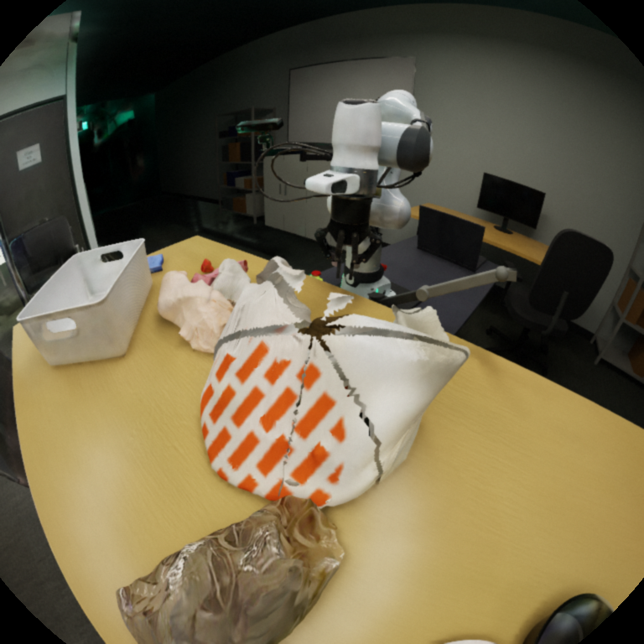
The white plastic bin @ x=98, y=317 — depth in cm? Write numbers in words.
Forty-six centimetres
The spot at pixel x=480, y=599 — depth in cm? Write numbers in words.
Twenty centimetres
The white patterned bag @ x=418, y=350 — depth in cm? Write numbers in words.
Thirty-three centimetres
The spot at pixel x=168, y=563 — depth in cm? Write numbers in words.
Twenty centimetres
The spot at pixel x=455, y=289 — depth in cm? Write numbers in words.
Sixty-three centimetres
